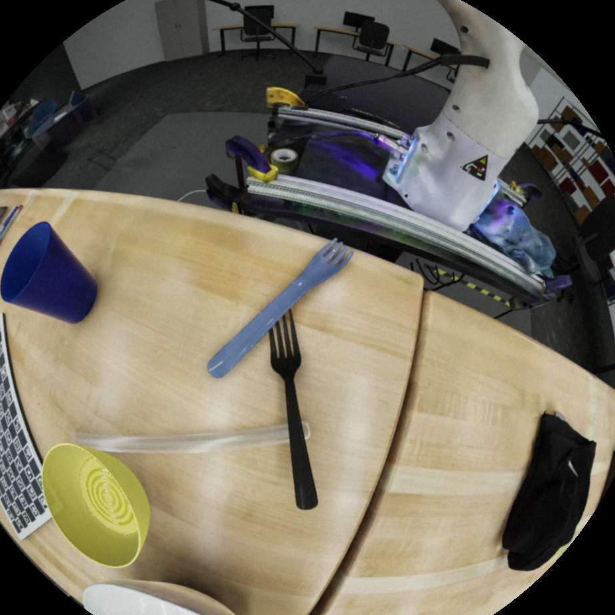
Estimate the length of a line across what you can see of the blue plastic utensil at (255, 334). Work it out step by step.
Actual size ≈ 14.7 cm
Endpoints: (213, 377), (327, 263)
Size in pixels = √((327 - 213)² + (377 - 263)²) = 161 px
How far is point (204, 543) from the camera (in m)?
0.146
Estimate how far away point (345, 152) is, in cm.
36.2
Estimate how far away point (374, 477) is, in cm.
17.6
